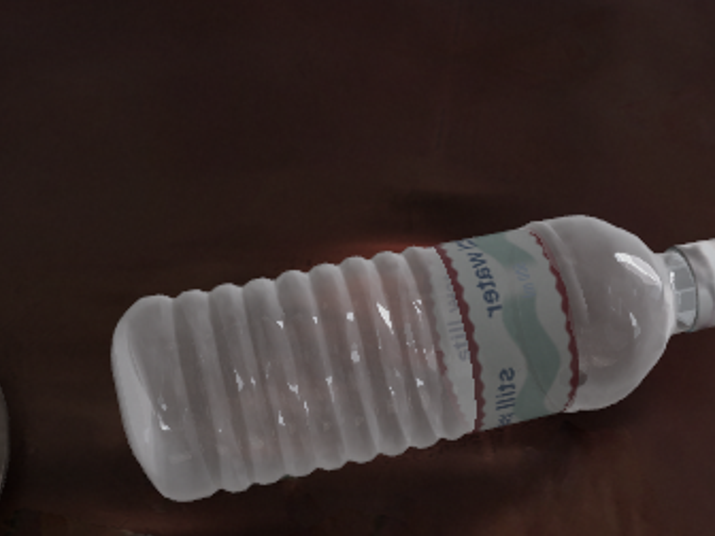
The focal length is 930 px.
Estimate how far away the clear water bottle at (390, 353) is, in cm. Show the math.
Real span ≈ 17.9 cm
Opposite edges: (119, 408), (695, 293)
Apparent span = √((695 - 119)² + (408 - 293)²) = 587 px
Distance from the camera = focal length · real span / apparent span = 930 · 17.9 / 587 = 28.4 cm
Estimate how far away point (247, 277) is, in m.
0.372
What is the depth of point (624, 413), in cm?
32.1
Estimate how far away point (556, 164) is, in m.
0.422
